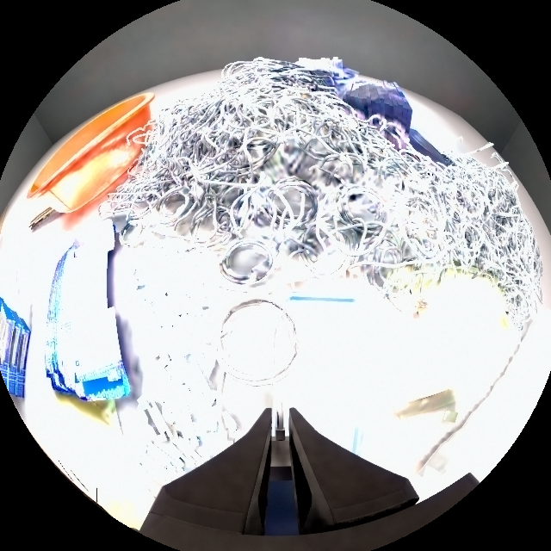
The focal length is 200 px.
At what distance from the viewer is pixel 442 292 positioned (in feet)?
0.565

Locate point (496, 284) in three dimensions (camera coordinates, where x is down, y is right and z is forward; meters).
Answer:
(0.013, 0.321, 0.163)

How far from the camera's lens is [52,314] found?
147 mm

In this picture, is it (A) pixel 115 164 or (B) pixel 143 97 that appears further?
(B) pixel 143 97

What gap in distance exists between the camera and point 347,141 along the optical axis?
171 millimetres

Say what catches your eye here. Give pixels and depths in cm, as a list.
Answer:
- flat carton [94,354]: 13.0 cm
- white coiled charging cable [294,346]: 10.2 cm
- yellow sheet [446,328]: 15.7 cm

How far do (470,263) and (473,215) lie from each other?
0.206ft

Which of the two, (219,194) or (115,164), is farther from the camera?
(115,164)

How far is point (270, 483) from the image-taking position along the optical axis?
0.331 ft

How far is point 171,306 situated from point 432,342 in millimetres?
259

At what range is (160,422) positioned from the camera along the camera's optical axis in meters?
0.120

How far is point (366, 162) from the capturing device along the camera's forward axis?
16.4 cm

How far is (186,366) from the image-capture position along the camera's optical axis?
0.145 metres

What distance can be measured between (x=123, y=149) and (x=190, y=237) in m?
0.241

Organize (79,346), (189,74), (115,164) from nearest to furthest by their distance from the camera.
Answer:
(79,346) < (115,164) < (189,74)

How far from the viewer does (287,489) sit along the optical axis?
9.8 cm

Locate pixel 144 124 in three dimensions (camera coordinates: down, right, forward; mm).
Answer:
(-282, -245, 242)

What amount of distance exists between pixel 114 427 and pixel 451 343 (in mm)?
371
